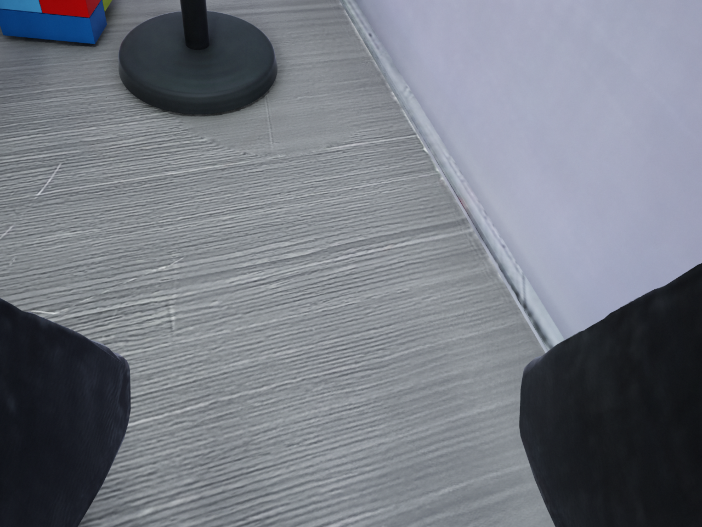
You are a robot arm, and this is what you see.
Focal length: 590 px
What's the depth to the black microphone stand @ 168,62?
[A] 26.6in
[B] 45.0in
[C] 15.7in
C

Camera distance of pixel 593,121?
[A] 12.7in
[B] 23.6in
A

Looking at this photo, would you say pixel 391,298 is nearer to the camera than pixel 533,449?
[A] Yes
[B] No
B

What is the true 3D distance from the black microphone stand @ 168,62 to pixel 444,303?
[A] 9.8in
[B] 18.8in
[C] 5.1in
A

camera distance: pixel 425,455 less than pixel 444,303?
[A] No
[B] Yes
B

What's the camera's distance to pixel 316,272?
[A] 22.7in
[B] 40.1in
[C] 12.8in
C

